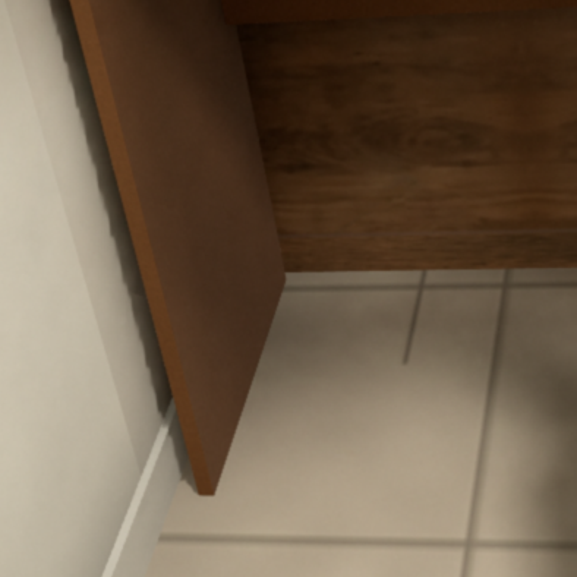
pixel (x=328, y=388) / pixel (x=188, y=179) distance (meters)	0.34
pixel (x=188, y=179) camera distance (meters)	1.65
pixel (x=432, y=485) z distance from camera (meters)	1.68
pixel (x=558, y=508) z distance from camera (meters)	1.62
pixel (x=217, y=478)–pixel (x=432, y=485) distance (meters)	0.24
